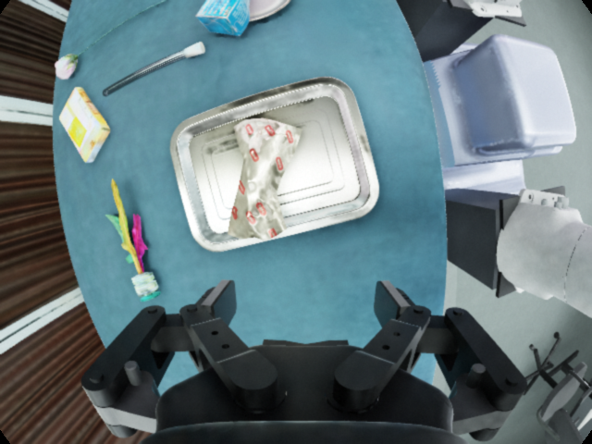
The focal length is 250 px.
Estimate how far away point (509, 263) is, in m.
0.285
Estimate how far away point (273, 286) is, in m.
0.338
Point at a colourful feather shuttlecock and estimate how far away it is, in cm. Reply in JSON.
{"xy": [141, 279], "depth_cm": 31.3}
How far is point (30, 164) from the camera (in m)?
0.324
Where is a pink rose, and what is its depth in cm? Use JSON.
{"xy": [64, 68], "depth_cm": 26.0}
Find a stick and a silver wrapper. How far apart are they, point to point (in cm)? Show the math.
Stick: pixel (154, 67), depth ≈ 28.0 cm
Silver wrapper: pixel (266, 220), depth ≈ 28.8 cm
Offset across the image ≈ 28.8 cm
Depth offset = 28.8 − 28.0 = 0.8 cm
Straight-line distance = √(offset across the image² + depth offset²) = √(28.8² + 0.8²) = 28.8 cm
